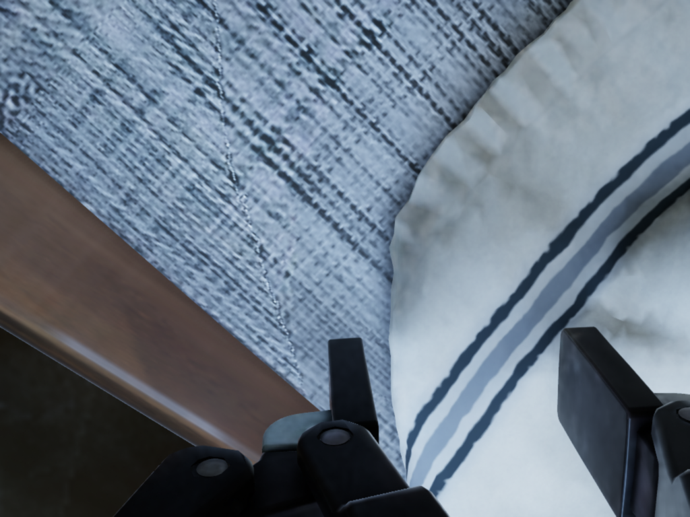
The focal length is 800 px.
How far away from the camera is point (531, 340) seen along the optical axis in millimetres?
186

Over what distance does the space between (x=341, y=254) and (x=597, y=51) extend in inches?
2.75

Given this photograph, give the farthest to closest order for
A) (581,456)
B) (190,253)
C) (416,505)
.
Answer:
(190,253)
(581,456)
(416,505)

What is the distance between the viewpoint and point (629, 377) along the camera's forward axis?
0.466 feet

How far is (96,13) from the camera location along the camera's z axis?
16.4 centimetres

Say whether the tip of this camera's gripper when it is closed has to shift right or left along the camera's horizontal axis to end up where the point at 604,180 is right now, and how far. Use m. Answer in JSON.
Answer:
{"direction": "right", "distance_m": 0.033}

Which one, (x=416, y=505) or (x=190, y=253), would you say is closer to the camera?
(x=416, y=505)

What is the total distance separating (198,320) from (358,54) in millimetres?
71

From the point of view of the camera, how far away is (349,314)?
187mm

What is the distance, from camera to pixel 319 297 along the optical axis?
18.5 centimetres

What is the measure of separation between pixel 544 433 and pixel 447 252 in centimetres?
5.2

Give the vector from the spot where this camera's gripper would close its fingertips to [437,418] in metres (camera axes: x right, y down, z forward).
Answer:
(-0.002, 0.014, 0.020)

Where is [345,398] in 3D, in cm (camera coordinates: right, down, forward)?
(0.0, 2.4, 13.9)

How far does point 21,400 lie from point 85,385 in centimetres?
3.8

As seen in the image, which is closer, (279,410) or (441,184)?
(441,184)

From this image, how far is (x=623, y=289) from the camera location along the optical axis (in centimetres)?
18.4

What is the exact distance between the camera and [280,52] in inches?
6.65

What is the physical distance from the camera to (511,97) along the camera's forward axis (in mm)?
171

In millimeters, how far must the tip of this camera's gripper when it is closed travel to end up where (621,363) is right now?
35

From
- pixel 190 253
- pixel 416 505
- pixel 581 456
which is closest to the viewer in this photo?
pixel 416 505

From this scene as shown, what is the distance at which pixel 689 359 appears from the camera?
0.620 ft

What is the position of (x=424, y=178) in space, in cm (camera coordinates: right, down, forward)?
(1.7, -1.7, 17.4)

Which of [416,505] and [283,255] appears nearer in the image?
[416,505]

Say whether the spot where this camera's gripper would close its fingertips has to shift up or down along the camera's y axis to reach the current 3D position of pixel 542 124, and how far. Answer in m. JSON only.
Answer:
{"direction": "up", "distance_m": 0.053}

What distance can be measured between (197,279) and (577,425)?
8.6 centimetres

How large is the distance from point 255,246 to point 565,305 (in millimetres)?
72

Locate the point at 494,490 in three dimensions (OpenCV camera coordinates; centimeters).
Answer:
(3.7, 5.7, 19.7)
